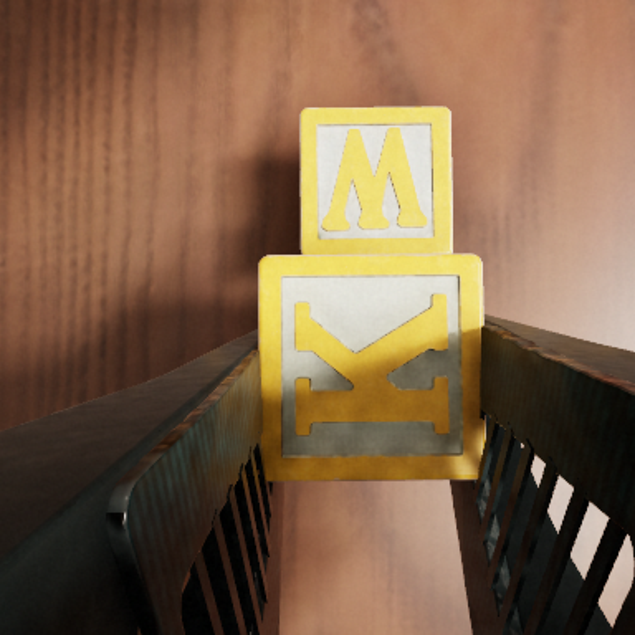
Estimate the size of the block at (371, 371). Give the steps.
Physical size ~ 2.9 cm
Opposite edges: (370, 254), (373, 480)
Size in pixels = sqrt((373 - 370)**2 + (480 - 254)**2) = 226 px
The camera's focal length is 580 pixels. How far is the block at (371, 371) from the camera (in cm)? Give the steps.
Distance = focal length * physical size / size in pixels = 580 * 2.9 / 226 = 7.4 cm
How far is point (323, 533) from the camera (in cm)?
14.0
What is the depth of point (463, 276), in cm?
7.6
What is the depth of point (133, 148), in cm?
14.3
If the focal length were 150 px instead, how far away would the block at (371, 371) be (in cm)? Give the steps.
Distance = focal length * physical size / size in pixels = 150 * 2.9 / 226 = 1.9 cm
